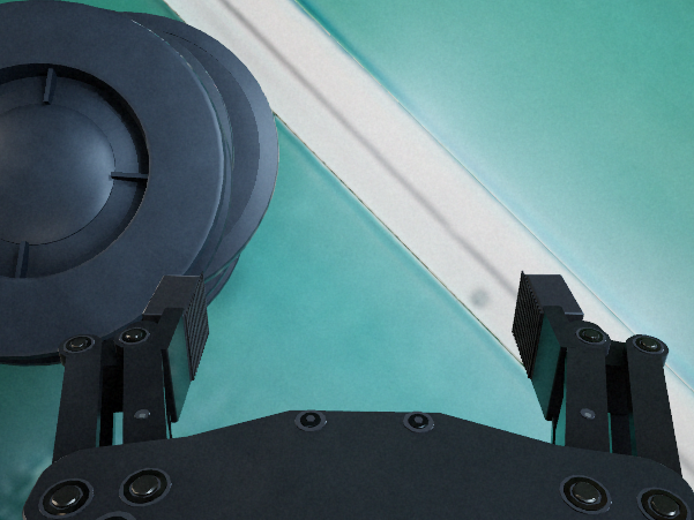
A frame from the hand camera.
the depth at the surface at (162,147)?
Roughly 20.3 centimeters from the viewpoint.

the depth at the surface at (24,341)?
Roughly 18.7 centimeters from the viewpoint.

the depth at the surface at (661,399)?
Roughly 11.3 centimeters from the viewpoint.

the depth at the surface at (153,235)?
Roughly 19.6 centimeters from the viewpoint.

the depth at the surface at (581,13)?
Roughly 34.7 centimeters from the viewpoint.

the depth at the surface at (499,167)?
Roughly 32.4 centimeters from the viewpoint.

